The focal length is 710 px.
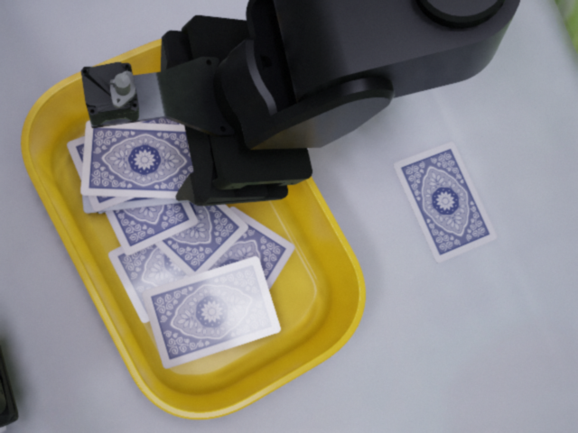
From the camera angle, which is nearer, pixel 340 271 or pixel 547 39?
pixel 340 271

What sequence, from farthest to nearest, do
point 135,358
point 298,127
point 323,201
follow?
1. point 323,201
2. point 135,358
3. point 298,127

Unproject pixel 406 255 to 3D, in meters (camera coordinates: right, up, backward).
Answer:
(0.091, -0.030, -0.547)

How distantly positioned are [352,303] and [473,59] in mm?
197

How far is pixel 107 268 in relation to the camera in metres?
0.502

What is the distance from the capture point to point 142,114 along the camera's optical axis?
1.226 ft

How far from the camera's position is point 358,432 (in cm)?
51.3

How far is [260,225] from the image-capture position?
20.68 inches

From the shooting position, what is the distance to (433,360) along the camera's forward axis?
533 mm

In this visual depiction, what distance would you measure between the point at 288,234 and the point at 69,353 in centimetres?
17.8

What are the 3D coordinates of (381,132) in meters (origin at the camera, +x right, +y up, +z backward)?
(0.074, 0.068, -0.566)

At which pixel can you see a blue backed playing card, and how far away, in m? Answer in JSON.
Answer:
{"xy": [442, 216], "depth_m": 0.558}

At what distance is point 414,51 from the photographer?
0.322 meters

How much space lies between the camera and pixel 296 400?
0.510m

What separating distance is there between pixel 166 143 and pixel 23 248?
0.411 ft

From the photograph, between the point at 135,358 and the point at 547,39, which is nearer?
the point at 135,358

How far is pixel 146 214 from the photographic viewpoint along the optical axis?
1.676 ft

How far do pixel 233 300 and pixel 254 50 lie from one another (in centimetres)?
20.5
